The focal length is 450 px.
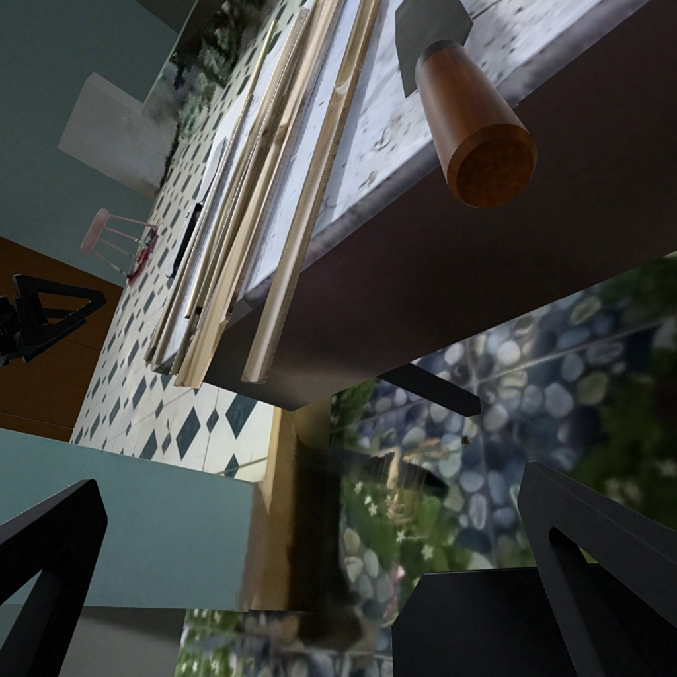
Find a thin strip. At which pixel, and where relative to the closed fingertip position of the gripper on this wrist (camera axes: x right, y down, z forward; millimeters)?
(197, 246), offset (-182, -158, 487)

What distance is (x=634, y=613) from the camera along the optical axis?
1.347 ft

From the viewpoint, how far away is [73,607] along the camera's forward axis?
0.299ft

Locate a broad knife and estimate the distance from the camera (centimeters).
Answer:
(484, 133), 17.1 centimeters

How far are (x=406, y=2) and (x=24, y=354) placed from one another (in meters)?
0.482

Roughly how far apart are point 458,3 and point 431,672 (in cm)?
66.3

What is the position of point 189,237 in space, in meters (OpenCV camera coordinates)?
(-0.215, -0.145, 0.643)

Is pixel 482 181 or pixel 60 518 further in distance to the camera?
pixel 482 181

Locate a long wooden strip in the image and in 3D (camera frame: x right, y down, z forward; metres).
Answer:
(341, 88), at (0.003, -0.224, 0.400)

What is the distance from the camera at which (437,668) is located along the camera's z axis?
1.738ft

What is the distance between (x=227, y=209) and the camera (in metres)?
0.539

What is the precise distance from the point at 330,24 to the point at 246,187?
0.681ft

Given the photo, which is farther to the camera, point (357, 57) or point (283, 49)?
point (283, 49)

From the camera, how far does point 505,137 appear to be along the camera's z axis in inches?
6.65

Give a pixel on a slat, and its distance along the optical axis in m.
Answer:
(200,354), 0.427 m

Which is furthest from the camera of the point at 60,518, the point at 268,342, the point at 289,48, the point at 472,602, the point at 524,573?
the point at 289,48

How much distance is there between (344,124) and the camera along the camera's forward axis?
0.368 metres

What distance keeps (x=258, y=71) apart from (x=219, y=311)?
0.509 metres

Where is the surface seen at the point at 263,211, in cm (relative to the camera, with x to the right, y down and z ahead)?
(-7.3, -12.3, 43.4)

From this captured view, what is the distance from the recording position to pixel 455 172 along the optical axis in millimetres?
180

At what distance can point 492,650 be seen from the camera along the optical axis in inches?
19.34
